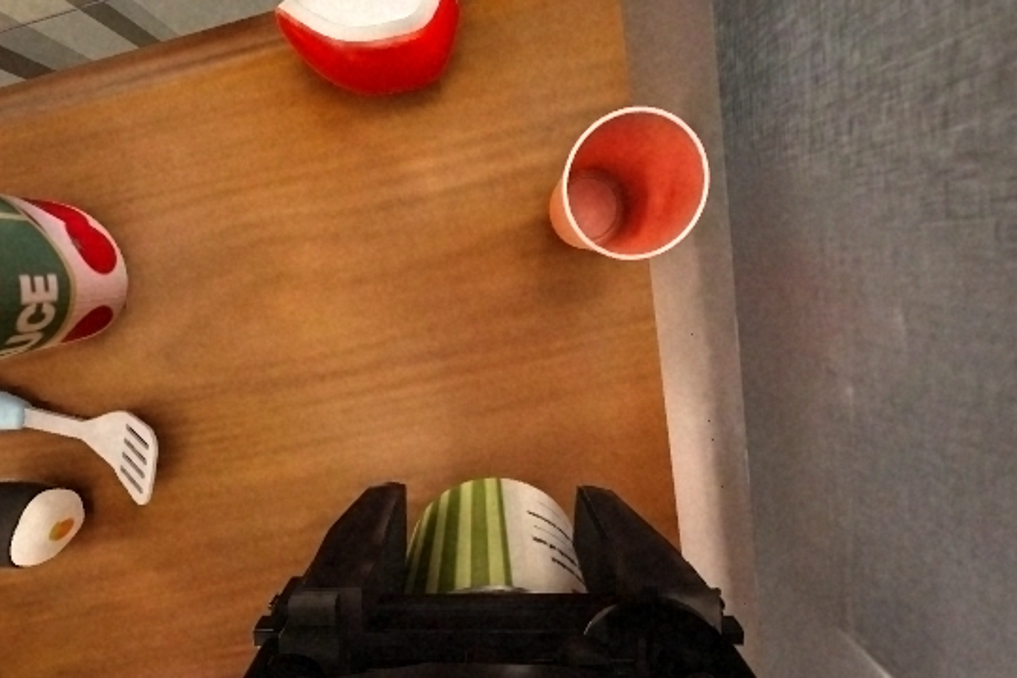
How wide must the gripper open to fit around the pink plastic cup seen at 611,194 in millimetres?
~44 mm

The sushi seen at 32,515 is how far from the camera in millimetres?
~174 mm

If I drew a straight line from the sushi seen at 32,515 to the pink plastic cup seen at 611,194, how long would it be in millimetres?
~274 mm

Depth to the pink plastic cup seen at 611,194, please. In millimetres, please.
~173 mm

